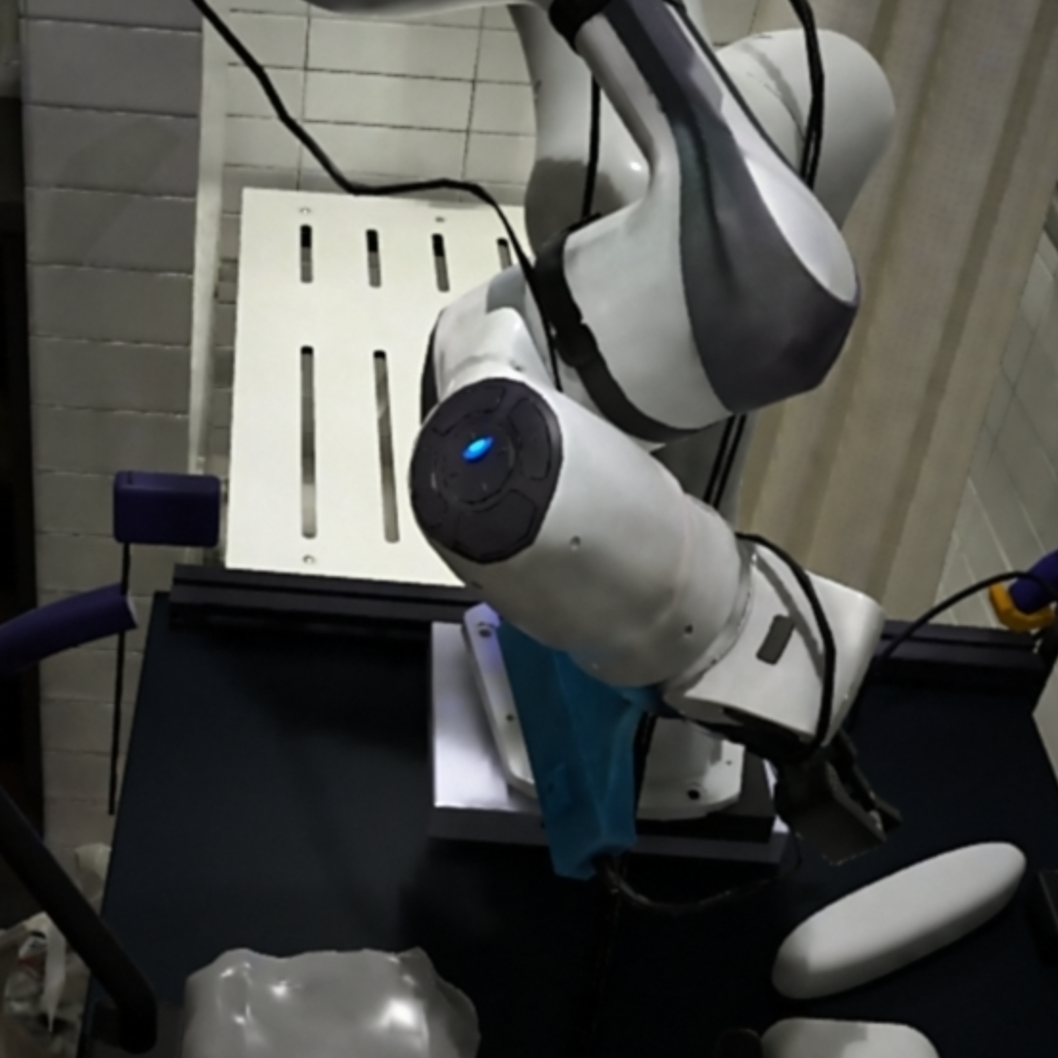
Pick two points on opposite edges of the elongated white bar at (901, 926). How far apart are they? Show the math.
Actual size ≈ 4.8 cm
Endpoints: (880, 880), (917, 960)
Apparent size = √((917 − 880)² + (960 − 880)²) = 88 px
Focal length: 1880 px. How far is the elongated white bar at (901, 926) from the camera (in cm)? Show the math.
Distance = focal length × actual size ÷ apparent size = 1880 × 4.8 ÷ 88 = 102.5 cm
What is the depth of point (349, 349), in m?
2.307
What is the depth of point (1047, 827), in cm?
116.3
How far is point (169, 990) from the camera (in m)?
1.009
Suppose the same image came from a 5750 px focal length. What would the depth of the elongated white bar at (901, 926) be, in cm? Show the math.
Distance = focal length × actual size ÷ apparent size = 5750 × 4.8 ÷ 88 = 313.6 cm
